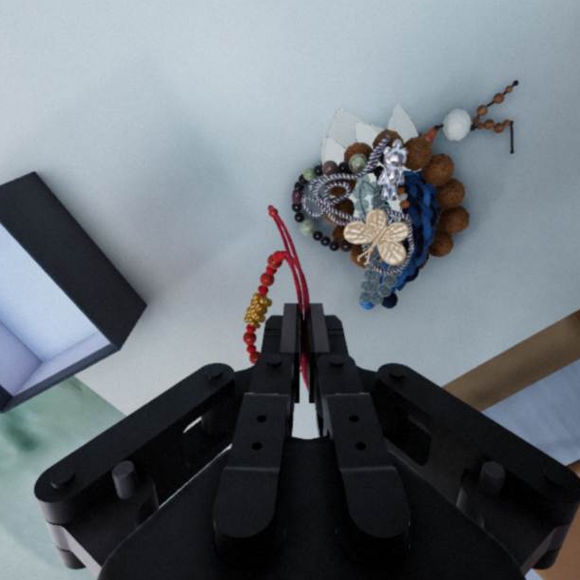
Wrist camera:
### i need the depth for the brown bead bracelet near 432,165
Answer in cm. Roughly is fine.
27

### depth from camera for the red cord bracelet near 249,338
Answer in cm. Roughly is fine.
20

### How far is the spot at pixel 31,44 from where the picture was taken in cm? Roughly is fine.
26

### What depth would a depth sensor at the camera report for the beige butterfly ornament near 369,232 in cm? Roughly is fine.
26

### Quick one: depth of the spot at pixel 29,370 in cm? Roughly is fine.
34

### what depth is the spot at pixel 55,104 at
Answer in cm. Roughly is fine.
27

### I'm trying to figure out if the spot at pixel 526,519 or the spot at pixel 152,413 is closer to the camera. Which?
spot at pixel 526,519

